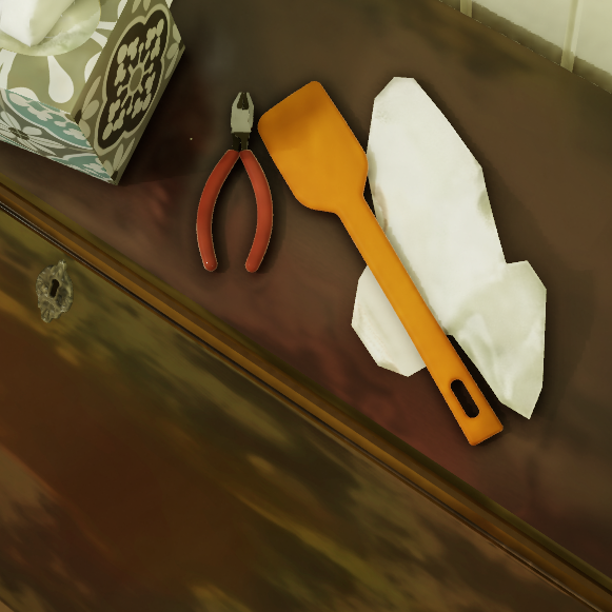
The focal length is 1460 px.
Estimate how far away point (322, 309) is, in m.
0.94
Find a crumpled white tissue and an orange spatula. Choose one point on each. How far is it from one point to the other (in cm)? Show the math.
Crumpled white tissue: at (405, 140), depth: about 96.7 cm
Orange spatula: at (326, 172), depth: about 96.1 cm
Offset across the image: about 5.7 cm
Depth offset = 96.7 - 96.1 = 0.6 cm
Straight-line distance = sqrt(offset across the image^2 + depth offset^2) = sqrt(5.7^2 + 0.6^2) = 5.7 cm
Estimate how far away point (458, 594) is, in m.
0.90
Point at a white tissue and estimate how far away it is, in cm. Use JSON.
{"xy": [24, 8], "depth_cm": 87.4}
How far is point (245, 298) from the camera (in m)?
0.95
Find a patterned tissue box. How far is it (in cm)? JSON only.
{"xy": [116, 83], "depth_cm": 91.7}
